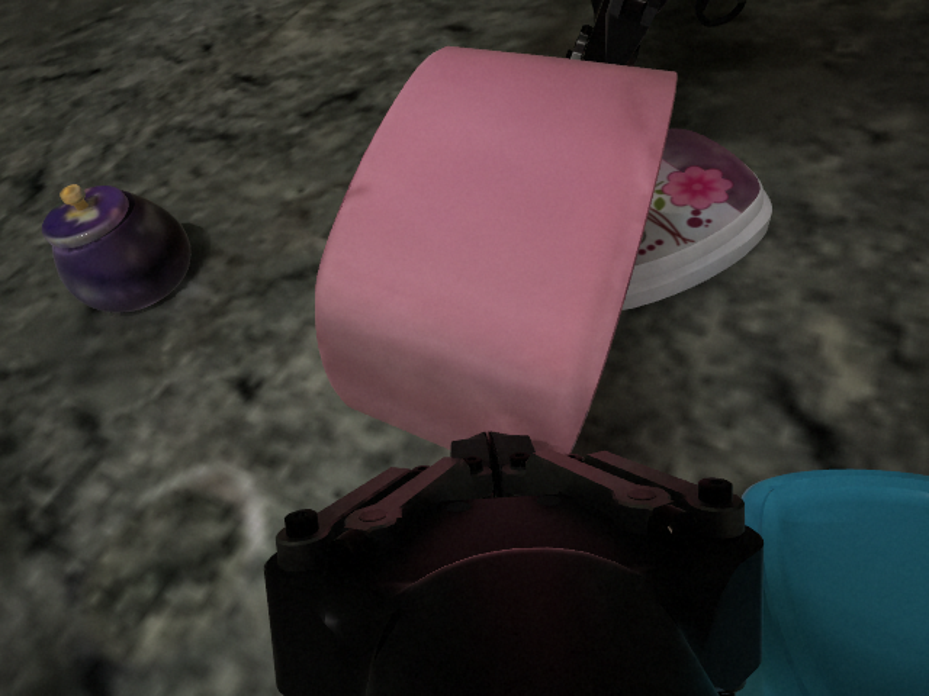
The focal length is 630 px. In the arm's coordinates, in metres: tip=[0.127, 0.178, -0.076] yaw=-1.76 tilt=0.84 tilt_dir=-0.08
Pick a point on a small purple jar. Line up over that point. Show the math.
Small purple jar: at (142, 238)
Spot straight below the gripper: (493, 460)
Error right in the image ≈ -0.238 m
Error up in the image ≈ 0.237 m
Image right, in the arm's axes = (cos(yaw), sin(yaw)) = (cos(-1.76), sin(-1.76)) = (-0.188, -0.982)
Image up, in the arm's axes = (-sin(yaw), cos(yaw)) = (0.982, -0.188)
Move = error right · image right + error up · image up = -0.238 · (-0.188, -0.982) + 0.237 · (0.982, -0.188) = (0.277, 0.189) m
Target = tip + move = (0.127, 0.178) + (0.277, 0.189) = (0.404, 0.367) m
Distance to move = √(0.277² + 0.189²) = 0.335 m
Already lined up (within 0.02 m)? 0.335 ≥ 0.02, so no
